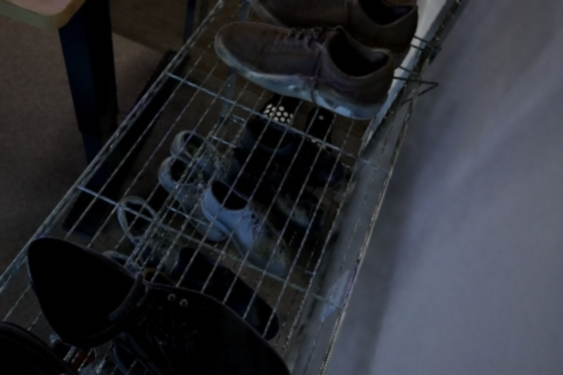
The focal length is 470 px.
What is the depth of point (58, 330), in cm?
45.7
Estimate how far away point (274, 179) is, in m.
1.085
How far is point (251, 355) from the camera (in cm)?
48.6
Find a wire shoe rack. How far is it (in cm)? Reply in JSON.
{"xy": [342, 189], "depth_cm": 132.0}
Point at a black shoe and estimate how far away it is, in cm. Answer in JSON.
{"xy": [116, 301], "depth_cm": 52.0}
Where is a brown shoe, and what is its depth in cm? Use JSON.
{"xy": [322, 56], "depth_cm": 69.5}
